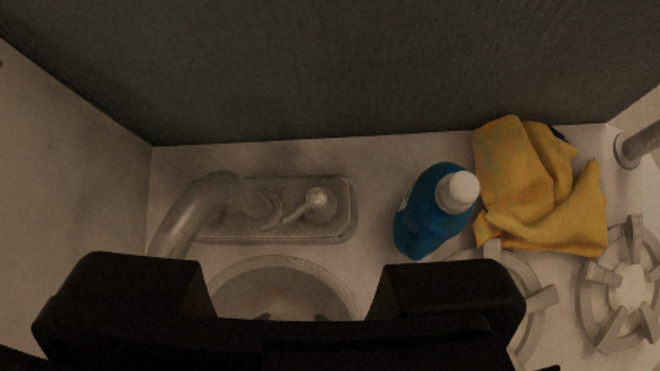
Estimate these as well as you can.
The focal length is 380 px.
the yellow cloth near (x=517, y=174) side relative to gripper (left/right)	Right
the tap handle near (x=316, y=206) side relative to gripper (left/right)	Right
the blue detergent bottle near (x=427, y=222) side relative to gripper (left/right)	Right
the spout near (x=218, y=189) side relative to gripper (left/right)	Left
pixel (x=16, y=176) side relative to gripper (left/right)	Left
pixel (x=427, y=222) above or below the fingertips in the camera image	Above
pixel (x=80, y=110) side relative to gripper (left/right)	Left
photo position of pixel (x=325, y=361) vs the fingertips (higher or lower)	Lower
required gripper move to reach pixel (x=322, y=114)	Right by 2.0 cm, up by 3.4 cm, forward by 17.2 cm
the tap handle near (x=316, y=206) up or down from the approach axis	Down
